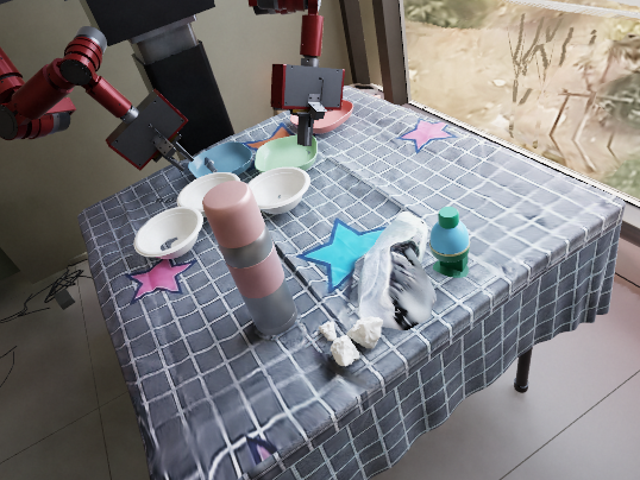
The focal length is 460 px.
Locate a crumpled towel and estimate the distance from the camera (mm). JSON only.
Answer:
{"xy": [393, 282], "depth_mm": 672}

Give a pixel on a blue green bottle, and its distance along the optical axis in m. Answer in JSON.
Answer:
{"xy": [451, 254], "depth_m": 0.651}

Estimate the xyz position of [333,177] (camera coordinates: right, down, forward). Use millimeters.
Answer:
(29, -133, 975)

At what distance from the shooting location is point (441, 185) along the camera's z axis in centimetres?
87.7

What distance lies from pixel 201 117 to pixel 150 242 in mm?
504

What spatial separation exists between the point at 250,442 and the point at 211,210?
11.22 inches

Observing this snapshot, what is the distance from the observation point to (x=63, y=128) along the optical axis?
3.550 ft

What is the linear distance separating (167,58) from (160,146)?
1.063 ft

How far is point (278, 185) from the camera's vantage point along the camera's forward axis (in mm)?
965

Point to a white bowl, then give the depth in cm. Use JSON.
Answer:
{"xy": [293, 190], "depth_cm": 95.5}

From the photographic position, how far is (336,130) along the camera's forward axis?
3.708ft

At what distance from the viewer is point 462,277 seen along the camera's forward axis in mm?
694

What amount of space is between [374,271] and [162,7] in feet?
2.760

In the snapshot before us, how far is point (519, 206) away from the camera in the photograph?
0.783 metres

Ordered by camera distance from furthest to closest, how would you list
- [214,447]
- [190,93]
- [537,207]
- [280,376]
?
[190,93]
[537,207]
[280,376]
[214,447]

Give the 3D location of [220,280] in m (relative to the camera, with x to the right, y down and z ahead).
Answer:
(-0.174, 0.072, 0.803)

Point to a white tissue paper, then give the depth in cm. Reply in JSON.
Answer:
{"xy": [368, 326], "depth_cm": 61.3}

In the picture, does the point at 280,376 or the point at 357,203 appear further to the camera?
the point at 357,203

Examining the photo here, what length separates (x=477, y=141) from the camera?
0.938 meters

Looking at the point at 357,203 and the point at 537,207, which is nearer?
the point at 537,207

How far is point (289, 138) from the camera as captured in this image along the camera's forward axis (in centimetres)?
109.4
